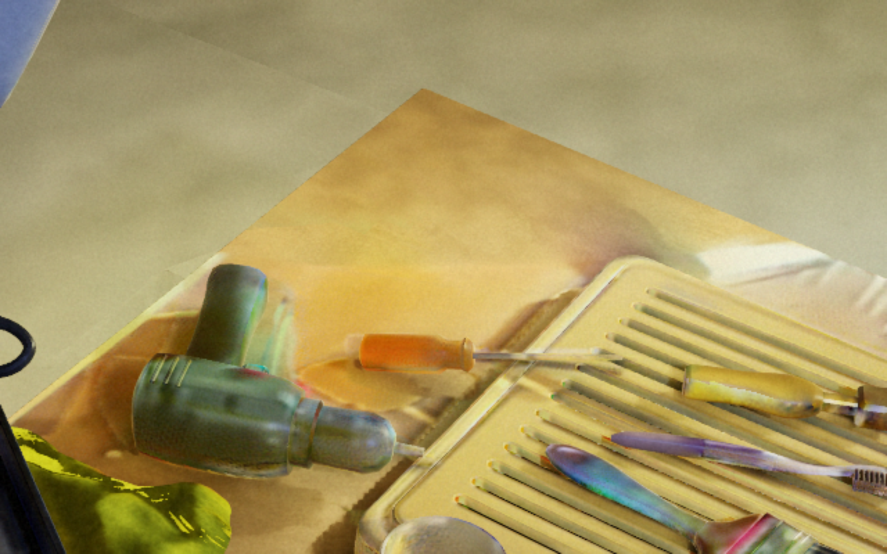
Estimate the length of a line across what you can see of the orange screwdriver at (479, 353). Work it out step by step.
Physical size ~ 15.6 cm
Opposite edges: (359, 353), (590, 353)
Apparent size = 590 - 359 = 231 px
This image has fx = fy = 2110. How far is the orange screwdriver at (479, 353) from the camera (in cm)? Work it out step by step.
Depth = focal length * physical size / apparent size = 2110 * 15.6 / 231 = 142.5 cm
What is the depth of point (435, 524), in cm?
121.2
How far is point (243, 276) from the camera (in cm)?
143.8
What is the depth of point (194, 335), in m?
1.385
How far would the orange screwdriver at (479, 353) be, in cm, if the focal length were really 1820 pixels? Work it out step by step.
Depth = focal length * physical size / apparent size = 1820 * 15.6 / 231 = 122.9 cm
